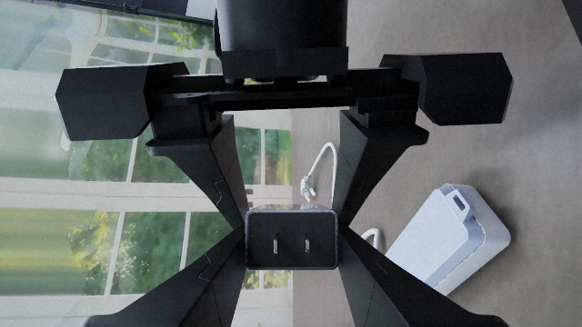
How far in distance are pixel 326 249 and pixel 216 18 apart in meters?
0.148

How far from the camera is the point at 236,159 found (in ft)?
0.524

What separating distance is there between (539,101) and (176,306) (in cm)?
21.5

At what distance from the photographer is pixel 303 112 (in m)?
0.773

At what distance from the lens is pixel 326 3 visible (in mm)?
104

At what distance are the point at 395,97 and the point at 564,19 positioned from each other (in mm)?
119

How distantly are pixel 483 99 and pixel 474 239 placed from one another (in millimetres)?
100

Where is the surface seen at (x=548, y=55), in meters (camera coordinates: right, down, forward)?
(0.151, -0.063, 0.163)

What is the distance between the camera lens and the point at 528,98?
0.567 ft

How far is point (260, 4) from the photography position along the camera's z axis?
0.100m

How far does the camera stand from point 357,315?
0.356 feet

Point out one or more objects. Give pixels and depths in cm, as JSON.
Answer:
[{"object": "power strip", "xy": [465, 240], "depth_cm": 17.3}, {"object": "silver charger adapter", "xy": [317, 237], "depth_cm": 12.6}]

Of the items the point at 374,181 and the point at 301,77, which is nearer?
the point at 374,181

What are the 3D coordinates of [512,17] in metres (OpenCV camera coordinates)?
(0.149, -0.098, 0.188)

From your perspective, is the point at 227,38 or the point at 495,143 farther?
the point at 495,143

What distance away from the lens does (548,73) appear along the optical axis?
16.3cm

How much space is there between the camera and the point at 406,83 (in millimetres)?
133

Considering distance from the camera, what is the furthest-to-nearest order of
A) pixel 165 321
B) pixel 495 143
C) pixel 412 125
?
pixel 495 143 > pixel 412 125 > pixel 165 321
